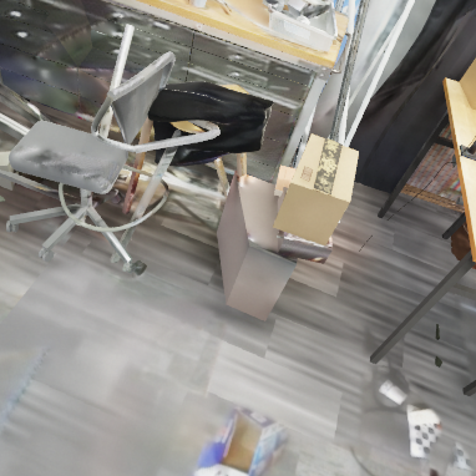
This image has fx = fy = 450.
[request] Edge to edge, how wide is the cardboard box located at (318,171)?
(a) 0.11 metres (b) 0.22 metres
[reply] b
[request] Give me a length estimate for the cardboard box located at (318,171).
(a) 1.92 metres (b) 0.68 metres (c) 1.15 metres (d) 0.41 metres
[reply] d
